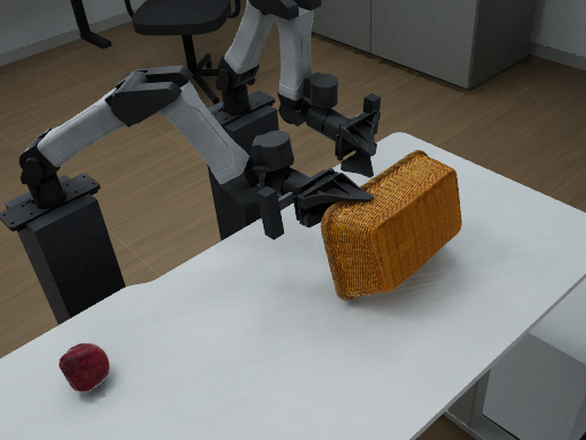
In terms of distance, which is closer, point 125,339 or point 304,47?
point 125,339

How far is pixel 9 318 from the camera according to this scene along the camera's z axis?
2.307 metres

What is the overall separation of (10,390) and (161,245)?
1528mm

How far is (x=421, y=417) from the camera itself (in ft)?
3.175

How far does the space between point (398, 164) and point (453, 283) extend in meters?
0.248

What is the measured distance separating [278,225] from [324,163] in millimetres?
1886

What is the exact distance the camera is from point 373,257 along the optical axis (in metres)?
1.063

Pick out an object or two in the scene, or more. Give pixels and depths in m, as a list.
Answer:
- dark red apple (91, 363): 1.028 m
- orange brown wicker basket (411, 196): 1.094 m

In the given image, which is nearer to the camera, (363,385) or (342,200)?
(363,385)

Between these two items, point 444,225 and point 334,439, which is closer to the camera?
point 334,439

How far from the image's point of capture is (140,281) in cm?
241.7

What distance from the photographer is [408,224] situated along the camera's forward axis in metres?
1.088

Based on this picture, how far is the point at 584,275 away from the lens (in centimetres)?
118.8

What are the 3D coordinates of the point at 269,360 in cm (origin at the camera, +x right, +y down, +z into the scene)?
(-3.9, 23.9, 107.6)

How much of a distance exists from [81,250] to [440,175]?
2.466 ft

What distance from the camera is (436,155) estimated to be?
1539 mm

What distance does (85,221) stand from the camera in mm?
1318

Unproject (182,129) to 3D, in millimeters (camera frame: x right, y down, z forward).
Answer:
(-195, -160, 1128)
